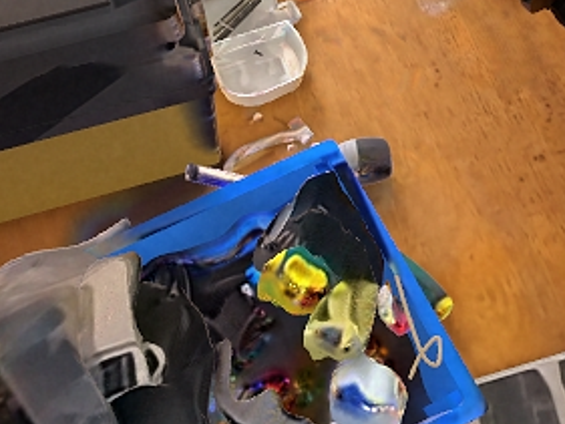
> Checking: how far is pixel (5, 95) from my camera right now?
Roughly 21.6 inches.
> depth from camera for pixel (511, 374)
Roughly 24.3 inches.
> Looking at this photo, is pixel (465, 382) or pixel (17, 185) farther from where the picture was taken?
Pixel (17, 185).
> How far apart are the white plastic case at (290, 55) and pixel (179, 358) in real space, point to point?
Roughly 11.5 inches.
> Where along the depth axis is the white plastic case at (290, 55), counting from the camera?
Roughly 29.8 inches.
